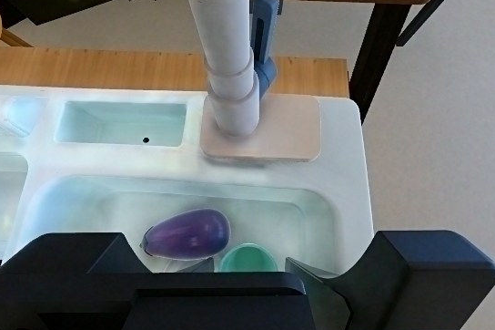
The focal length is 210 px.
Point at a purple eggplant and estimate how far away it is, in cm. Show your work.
Position in the image: (207, 228)
Endpoints: (139, 246), (230, 228)
Span in pixels = √((230 - 139)² + (246 - 228)²) = 93 px
Physical span ≈ 7.6 cm
Depth = focal length × physical span / span in pixels = 210 × 7.6 / 93 = 17.2 cm
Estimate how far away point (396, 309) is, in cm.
4.7
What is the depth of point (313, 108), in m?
0.154
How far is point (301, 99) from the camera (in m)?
0.155
